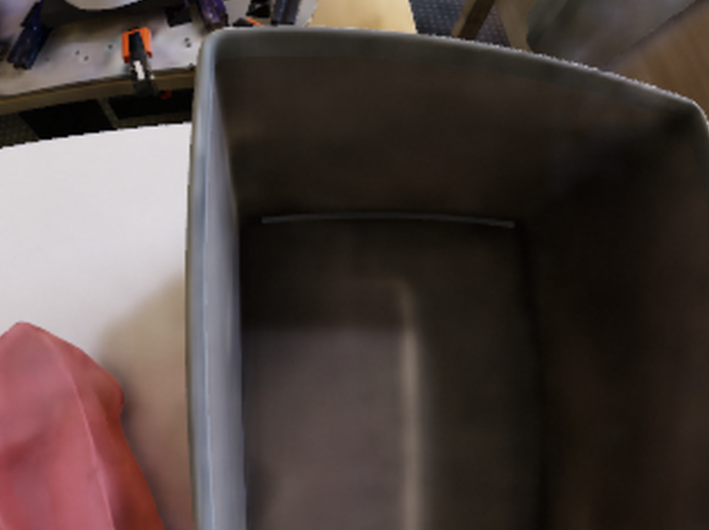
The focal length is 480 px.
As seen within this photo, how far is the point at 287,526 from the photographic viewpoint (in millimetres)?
188

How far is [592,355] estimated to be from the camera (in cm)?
18.0

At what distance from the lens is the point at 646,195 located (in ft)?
0.48

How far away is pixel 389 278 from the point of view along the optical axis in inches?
8.77

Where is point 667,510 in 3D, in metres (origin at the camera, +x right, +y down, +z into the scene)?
(0.108, 0.078, 0.124)

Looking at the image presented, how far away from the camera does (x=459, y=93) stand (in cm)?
12.6

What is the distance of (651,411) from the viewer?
14.1cm

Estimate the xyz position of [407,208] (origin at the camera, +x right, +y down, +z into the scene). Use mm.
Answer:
(25, -26, 225)

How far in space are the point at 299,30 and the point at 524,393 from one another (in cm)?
19.1

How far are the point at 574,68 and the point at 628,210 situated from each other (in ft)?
0.23

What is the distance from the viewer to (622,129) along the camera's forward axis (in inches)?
5.44

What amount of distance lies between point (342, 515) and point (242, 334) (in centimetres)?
9.3

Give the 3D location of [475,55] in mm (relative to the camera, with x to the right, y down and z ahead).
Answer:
(30, -51, 108)

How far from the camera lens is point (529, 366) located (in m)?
0.22

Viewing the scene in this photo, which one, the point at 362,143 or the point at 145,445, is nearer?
the point at 362,143

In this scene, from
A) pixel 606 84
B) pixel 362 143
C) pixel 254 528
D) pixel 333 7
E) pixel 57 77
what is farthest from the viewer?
pixel 333 7

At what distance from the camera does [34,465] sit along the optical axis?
12.9 cm

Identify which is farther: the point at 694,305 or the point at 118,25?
the point at 118,25

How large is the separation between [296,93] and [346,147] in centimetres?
3.7

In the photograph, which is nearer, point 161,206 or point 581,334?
point 581,334

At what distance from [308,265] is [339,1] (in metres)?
0.42

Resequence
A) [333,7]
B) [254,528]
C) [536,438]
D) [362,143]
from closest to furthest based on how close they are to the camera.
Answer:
[362,143]
[254,528]
[536,438]
[333,7]

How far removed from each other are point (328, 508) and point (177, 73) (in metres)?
0.44
